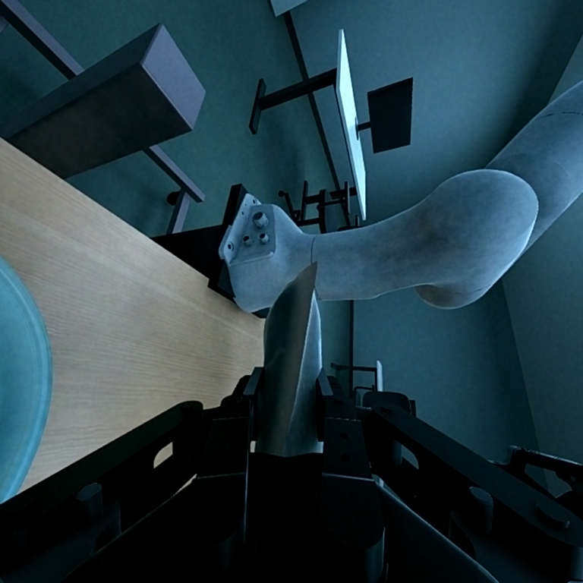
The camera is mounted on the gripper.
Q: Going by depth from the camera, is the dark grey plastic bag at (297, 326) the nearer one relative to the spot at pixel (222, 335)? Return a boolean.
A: True
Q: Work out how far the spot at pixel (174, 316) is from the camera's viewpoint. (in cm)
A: 32.2 centimetres
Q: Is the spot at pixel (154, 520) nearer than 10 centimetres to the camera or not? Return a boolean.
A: True
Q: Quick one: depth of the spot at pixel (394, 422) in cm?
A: 9.0 centimetres
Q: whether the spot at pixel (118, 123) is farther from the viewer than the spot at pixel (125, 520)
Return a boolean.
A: True
